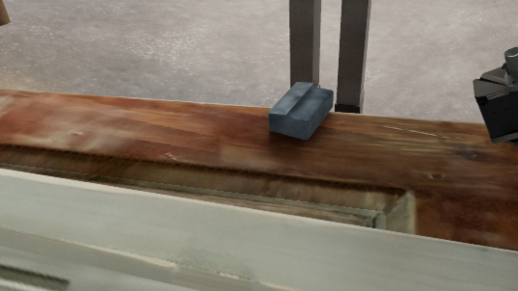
<question>depth of the blue-grey rectangular block
Tell me briefly.</question>
<answer>Roughly 52.2 cm.</answer>
<question>The blue-grey rectangular block width? Answer in a sentence.</question>
<answer>I'd put it at 5.7 cm.</answer>
